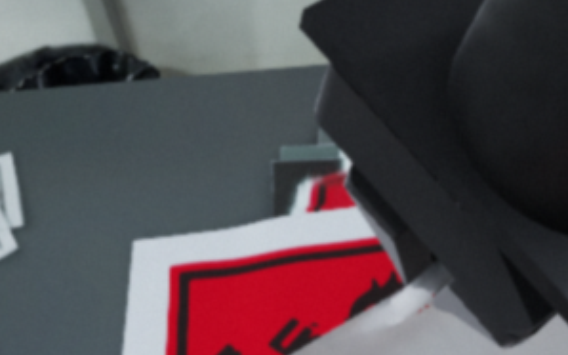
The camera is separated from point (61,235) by 85.0 cm.
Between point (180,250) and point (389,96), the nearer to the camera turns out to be point (389,96).
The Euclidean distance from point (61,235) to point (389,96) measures 74.1 cm.
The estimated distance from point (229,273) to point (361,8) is 62.6 cm.
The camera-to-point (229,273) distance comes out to 77.6 cm.
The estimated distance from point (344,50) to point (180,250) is 66.3 cm.
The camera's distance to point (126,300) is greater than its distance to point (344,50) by 61.4 cm.
